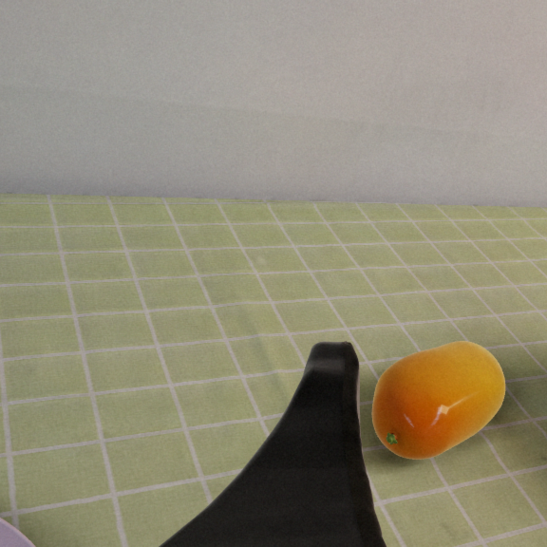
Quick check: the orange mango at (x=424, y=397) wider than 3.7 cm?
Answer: yes
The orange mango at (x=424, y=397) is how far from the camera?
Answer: around 0.432 m
